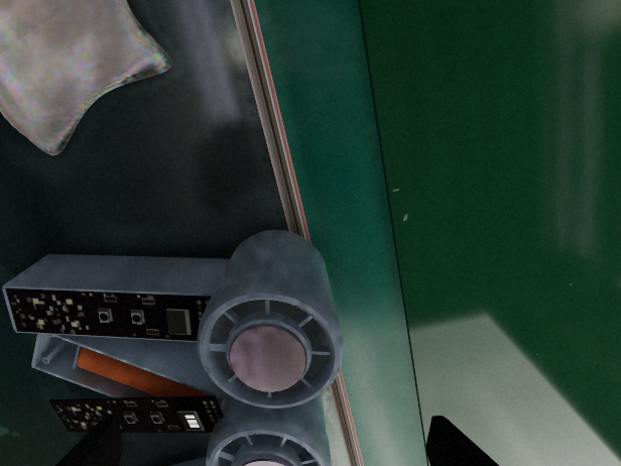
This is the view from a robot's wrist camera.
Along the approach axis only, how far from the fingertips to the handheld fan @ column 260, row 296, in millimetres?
About 33 millimetres.
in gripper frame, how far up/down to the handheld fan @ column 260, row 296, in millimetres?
Up: 22 millimetres.
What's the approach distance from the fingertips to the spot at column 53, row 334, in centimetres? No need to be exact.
About 6 centimetres.
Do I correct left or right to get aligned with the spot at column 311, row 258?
Right.
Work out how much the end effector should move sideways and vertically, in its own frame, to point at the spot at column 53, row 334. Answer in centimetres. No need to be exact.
Left: 10 centimetres / down: 2 centimetres.
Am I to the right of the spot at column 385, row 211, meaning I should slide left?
No.
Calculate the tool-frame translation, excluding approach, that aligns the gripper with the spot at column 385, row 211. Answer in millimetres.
Right: 61 millimetres / up: 29 millimetres.
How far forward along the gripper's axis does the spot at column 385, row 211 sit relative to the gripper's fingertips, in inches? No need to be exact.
About 4 inches.
